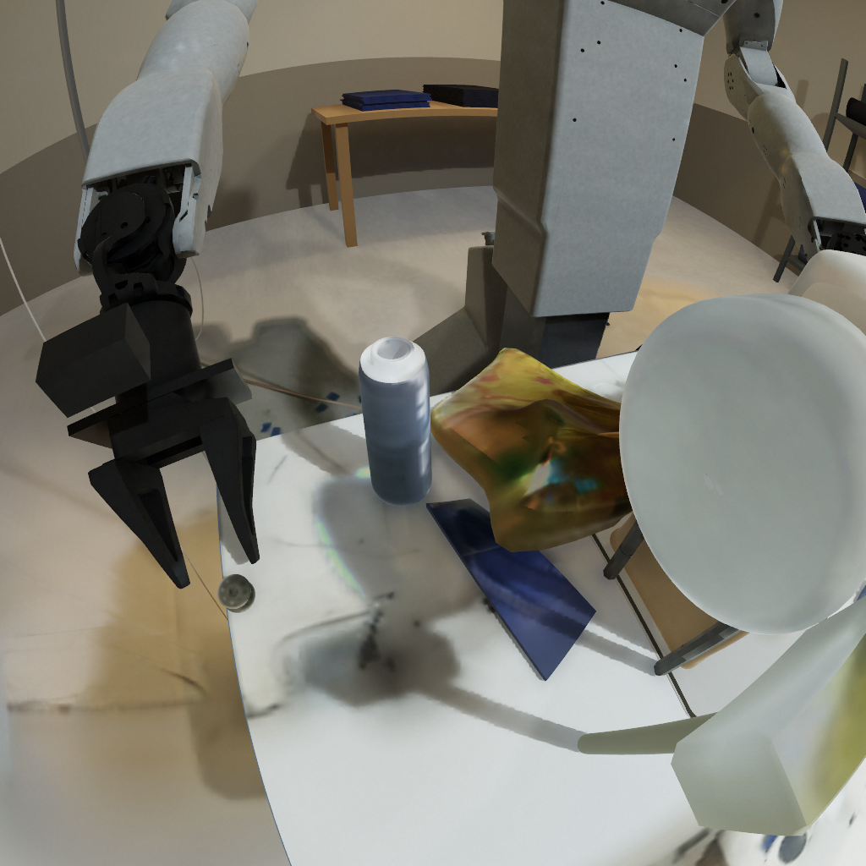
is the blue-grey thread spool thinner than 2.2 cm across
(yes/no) no
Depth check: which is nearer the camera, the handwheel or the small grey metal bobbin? the handwheel
